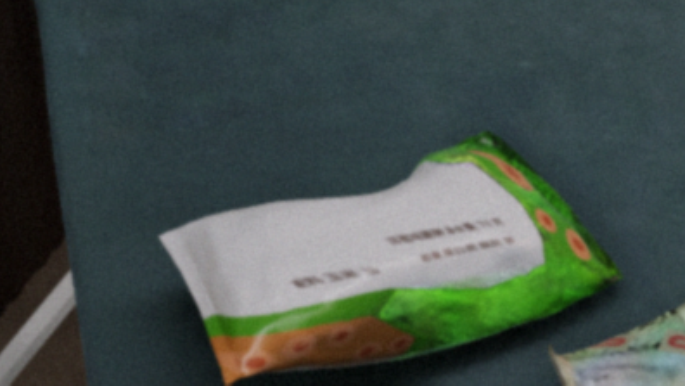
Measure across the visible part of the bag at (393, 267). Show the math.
Actual size: about 7.0 cm
Edge pixels: (371, 194), (420, 354)
Apparent size = sqrt((420 - 371)^2 + (354 - 194)^2) = 167 px
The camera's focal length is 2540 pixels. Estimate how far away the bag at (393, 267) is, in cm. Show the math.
Depth = focal length * actual size / apparent size = 2540 * 7.0 / 167 = 106.5 cm
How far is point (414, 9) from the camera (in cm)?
121.2
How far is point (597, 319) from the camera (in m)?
1.085
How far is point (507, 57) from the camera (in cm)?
119.1
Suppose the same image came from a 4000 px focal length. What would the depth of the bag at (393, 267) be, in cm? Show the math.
Depth = focal length * actual size / apparent size = 4000 * 7.0 / 167 = 167.7 cm
